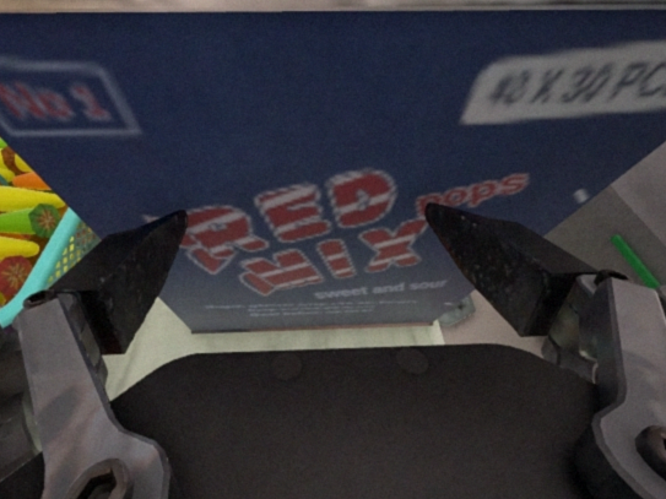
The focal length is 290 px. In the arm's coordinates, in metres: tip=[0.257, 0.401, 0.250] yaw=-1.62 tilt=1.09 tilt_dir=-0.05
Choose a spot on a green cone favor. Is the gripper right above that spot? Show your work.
Green cone favor: at (38, 224)
Going straight down, the gripper lands at: (298, 325)
Gap right in the image ≈ -0.247 m
Gap up in the image ≈ 0.085 m
Image right, in the arm's axes = (cos(yaw), sin(yaw)) = (cos(-1.62), sin(-1.62)) = (-0.049, -0.999)
Image up, in the arm's axes = (-sin(yaw), cos(yaw)) = (0.999, -0.049)
Move = gap right × image right + gap up × image up = -0.247 × (-0.049, -0.999) + 0.085 × (0.999, -0.049) = (0.097, 0.243) m
Target = tip + move = (0.257, 0.401) + (0.097, 0.243) = (0.354, 0.644) m
Length of the move = √(0.097² + 0.243²) = 0.262 m
Lined up (within 0.02 m)? 0.262 ≥ 0.02, so no
